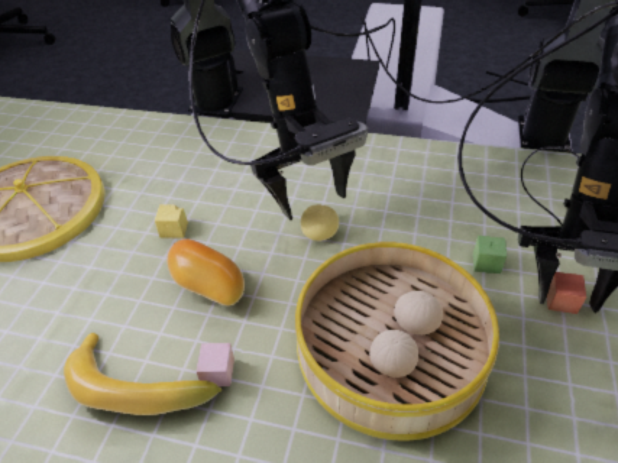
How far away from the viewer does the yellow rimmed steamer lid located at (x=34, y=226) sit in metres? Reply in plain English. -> It's roughly 0.741 meters from the lens.
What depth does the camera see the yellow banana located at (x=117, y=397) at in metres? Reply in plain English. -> Close to 0.540 meters.
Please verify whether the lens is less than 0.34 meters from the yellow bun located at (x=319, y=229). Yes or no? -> no
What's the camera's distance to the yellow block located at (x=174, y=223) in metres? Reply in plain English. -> Approximately 0.728 meters.
